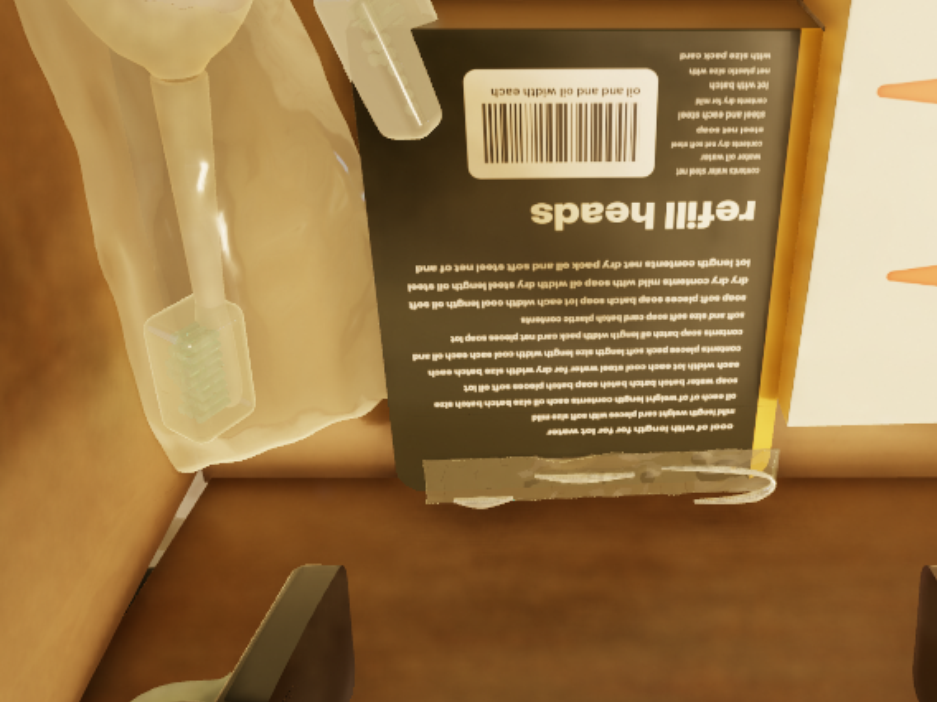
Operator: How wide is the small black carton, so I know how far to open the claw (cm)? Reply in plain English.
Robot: Roughly 8.2 centimeters.
